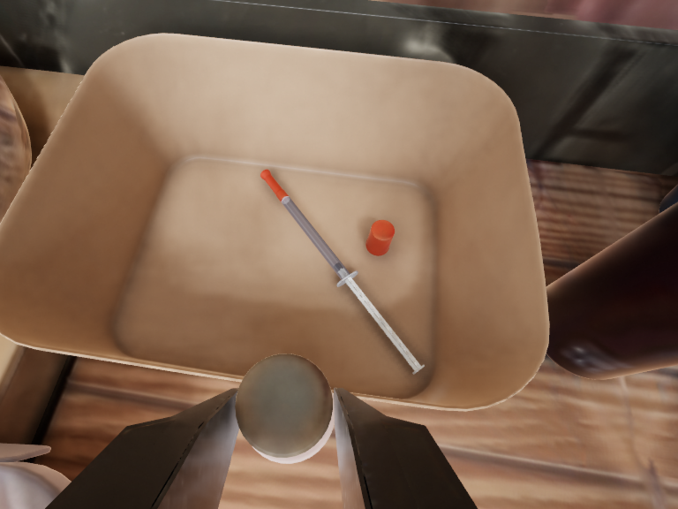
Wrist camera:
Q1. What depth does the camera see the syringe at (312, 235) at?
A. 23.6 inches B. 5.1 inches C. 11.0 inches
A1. C

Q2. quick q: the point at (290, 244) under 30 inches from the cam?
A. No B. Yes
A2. B

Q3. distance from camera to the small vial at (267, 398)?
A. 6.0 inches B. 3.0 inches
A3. B

